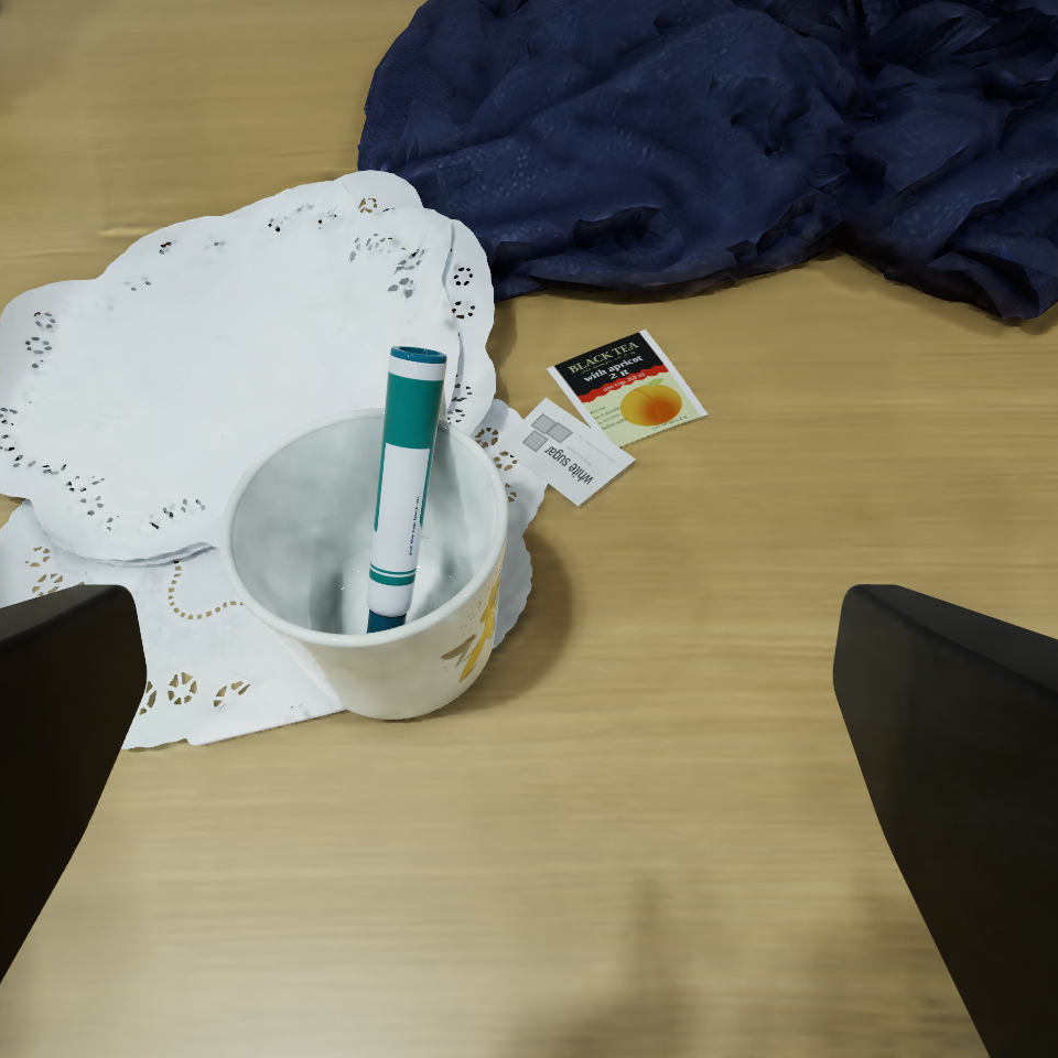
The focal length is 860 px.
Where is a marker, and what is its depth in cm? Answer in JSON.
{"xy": [405, 517], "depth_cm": 29.9}
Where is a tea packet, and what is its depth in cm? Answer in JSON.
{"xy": [628, 386], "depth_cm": 42.8}
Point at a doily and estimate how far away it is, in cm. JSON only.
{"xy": [331, 333], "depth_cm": 44.8}
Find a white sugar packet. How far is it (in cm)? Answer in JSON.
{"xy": [548, 451], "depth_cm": 40.4}
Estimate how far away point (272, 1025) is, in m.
0.279
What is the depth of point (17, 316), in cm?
45.0
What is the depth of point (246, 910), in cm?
29.9
